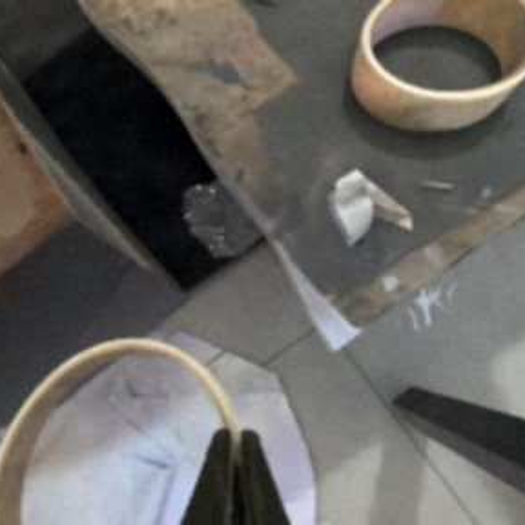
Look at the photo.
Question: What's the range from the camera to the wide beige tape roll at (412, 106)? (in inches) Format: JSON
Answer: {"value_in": 6.3}

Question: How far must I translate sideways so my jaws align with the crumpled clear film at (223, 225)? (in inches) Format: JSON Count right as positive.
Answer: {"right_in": -0.4}

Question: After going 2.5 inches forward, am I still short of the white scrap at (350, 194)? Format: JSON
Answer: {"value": true}

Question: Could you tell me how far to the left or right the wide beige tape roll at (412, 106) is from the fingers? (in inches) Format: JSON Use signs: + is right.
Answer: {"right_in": 3.8}

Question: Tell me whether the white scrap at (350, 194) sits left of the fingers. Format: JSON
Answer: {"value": false}

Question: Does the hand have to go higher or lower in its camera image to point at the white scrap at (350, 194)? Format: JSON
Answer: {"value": "up"}

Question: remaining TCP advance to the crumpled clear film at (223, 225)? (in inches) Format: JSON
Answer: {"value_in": 4.6}

